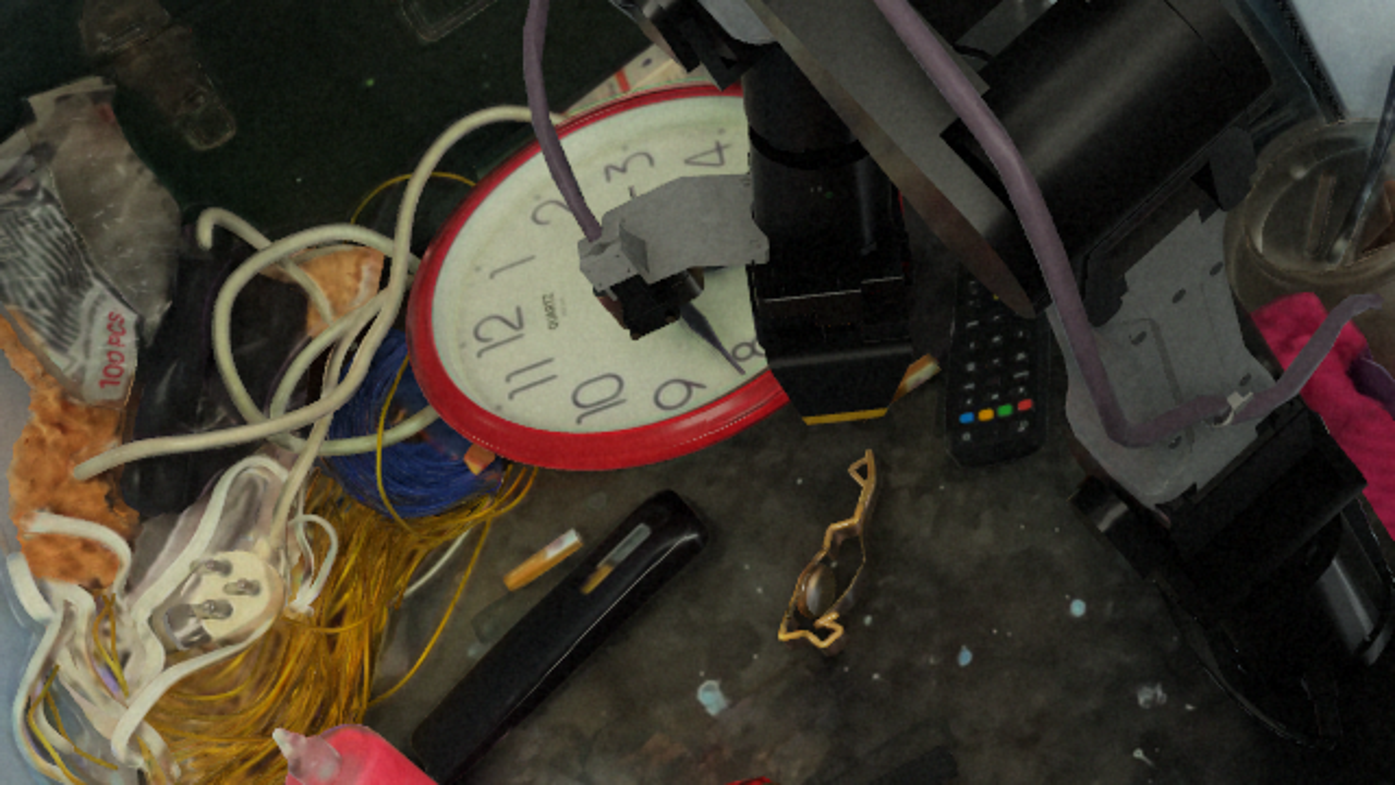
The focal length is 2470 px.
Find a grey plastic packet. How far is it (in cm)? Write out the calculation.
Location: (55, 166)
Opposite edges: (91, 78), (91, 405)
Size in pixels = 405 - 78 = 327 px
Actual size ≈ 17.4 cm
Distance = focal length · actual size / size in pixels = 2470 · 17.4 / 327 = 131.4 cm
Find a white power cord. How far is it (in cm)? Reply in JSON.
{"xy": [219, 592], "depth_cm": 125.5}
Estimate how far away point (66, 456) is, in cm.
130.5
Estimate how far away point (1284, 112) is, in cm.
180.1
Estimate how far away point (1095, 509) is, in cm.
91.3
